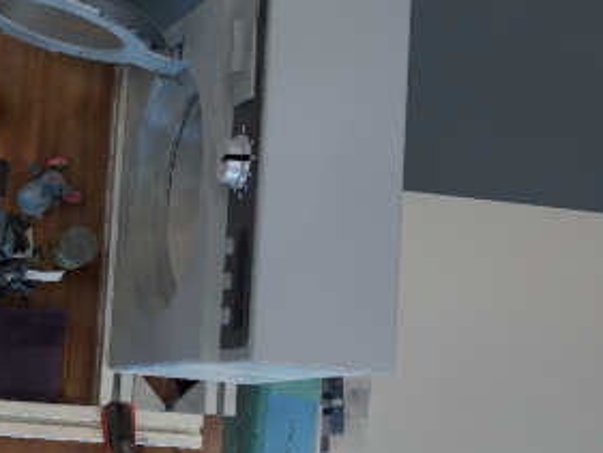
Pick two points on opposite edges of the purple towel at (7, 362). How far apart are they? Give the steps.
Actual size ~ 10.0 cm
Edges: (5, 397), (11, 307)
Apparent size = sqrt((11 - 5)**2 + (397 - 307)**2) = 90 px
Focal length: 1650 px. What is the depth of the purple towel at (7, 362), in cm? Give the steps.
Distance from the camera = focal length * actual size / apparent size = 1650 * 10.0 / 90 = 183.3 cm
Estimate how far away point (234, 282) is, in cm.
149.0
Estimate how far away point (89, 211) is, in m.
1.899
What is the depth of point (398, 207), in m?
1.477
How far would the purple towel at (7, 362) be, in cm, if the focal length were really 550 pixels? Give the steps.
Distance from the camera = focal length * actual size / apparent size = 550 * 10.0 / 90 = 61.1 cm
